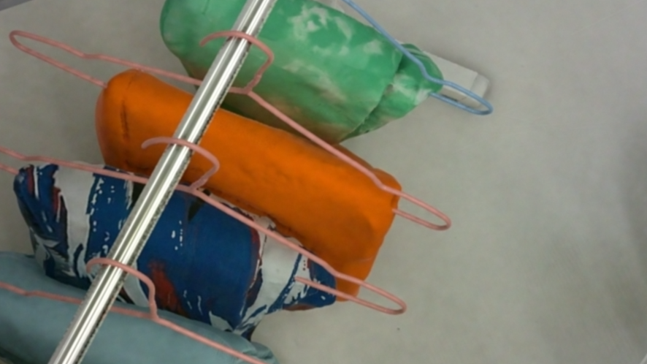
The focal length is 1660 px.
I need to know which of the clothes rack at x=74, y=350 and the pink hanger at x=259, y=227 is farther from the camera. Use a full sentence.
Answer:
Between the clothes rack at x=74, y=350 and the pink hanger at x=259, y=227, the greater distance from the camera belongs to the pink hanger.
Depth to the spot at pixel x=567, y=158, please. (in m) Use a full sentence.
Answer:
In this image, the depth of the spot at pixel x=567, y=158 is roughly 1.68 meters.
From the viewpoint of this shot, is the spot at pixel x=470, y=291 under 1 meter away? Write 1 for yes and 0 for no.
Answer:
0
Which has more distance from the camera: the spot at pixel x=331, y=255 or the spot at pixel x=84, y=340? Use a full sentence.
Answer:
From the camera's viewpoint, the farther of the spot at pixel x=84, y=340 and the spot at pixel x=331, y=255 is the spot at pixel x=331, y=255.
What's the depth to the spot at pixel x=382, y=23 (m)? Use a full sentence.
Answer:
The spot at pixel x=382, y=23 lies at roughly 1.71 meters from the camera.
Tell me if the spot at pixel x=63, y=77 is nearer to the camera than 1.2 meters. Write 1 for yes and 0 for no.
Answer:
0
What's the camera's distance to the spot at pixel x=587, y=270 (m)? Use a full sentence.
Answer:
Relative to the camera, the spot at pixel x=587, y=270 sits at a depth of 1.65 meters.
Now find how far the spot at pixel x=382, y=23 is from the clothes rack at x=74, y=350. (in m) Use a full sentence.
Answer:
The segment joining the clothes rack at x=74, y=350 and the spot at pixel x=382, y=23 has a length of 0.69 meters.
